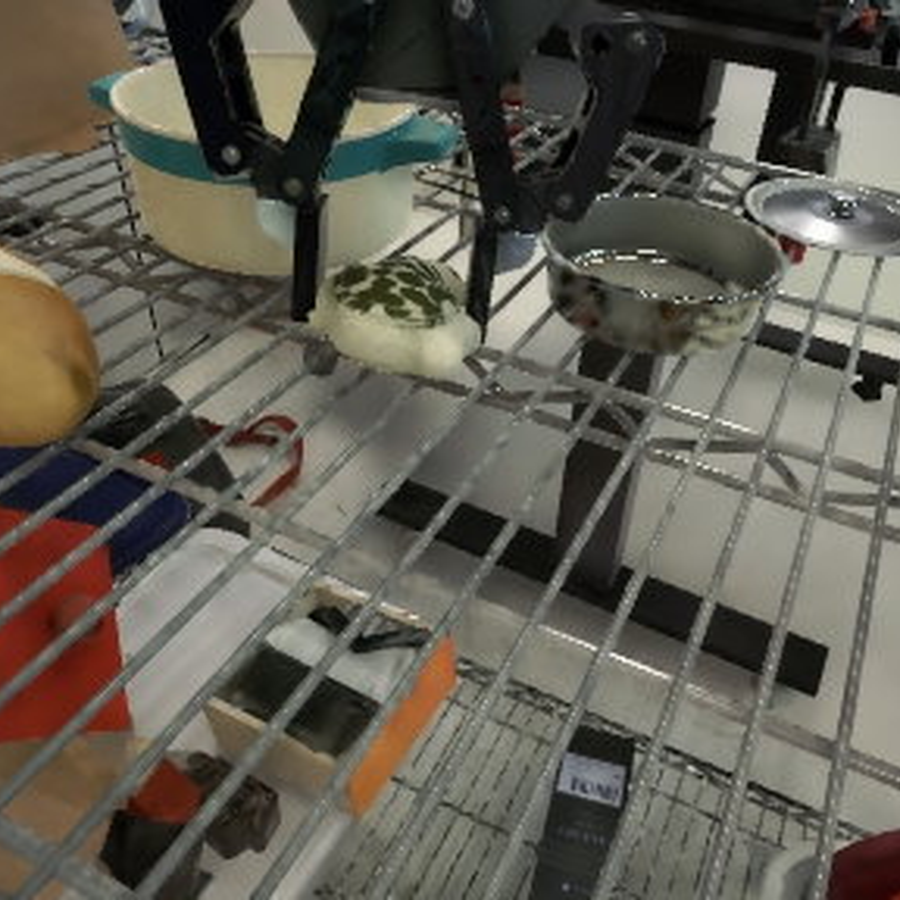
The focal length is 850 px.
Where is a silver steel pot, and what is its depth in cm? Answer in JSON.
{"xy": [664, 260], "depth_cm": 39.4}
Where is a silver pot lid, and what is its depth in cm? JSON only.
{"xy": [842, 204], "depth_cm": 43.8}
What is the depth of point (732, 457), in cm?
144.4
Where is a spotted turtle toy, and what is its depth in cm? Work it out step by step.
Position in the image: (376, 304)
Edge pixels: (315, 299), (480, 328)
Apparent size = √((480 - 315)² + (328 - 299)²) = 168 px
Actual size ≈ 5.4 cm
Distance = focal length × actual size / apparent size = 850 × 5.4 / 168 = 27.3 cm
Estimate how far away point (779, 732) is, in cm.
20.9
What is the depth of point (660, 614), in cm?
106.6
